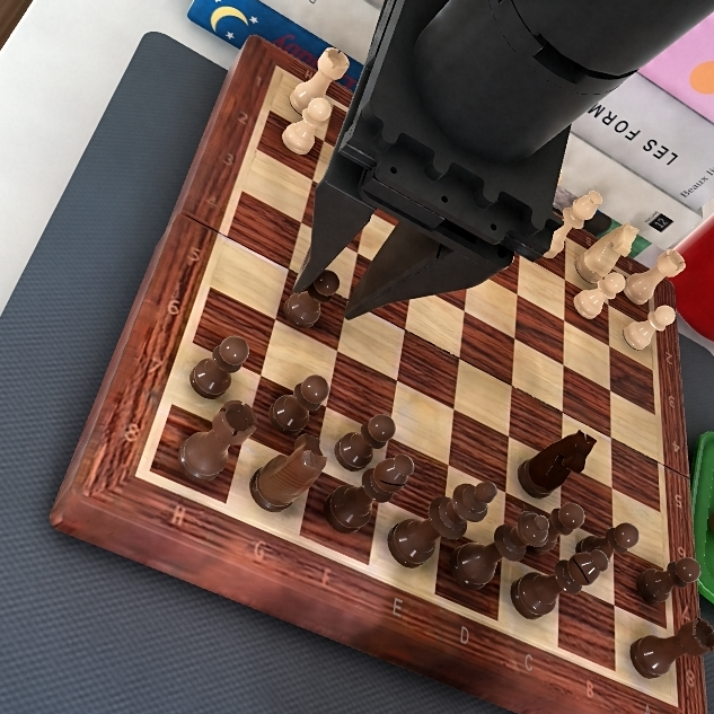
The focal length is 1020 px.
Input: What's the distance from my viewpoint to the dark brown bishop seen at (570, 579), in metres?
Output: 0.395
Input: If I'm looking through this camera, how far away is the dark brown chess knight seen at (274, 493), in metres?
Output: 0.367
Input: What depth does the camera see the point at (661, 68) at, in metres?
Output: 0.531
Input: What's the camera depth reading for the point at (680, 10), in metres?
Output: 0.272
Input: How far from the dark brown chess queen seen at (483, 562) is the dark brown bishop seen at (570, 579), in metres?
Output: 0.034
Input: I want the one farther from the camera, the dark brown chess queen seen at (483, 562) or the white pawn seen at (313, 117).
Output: white pawn
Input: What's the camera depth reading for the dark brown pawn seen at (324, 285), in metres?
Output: 0.413
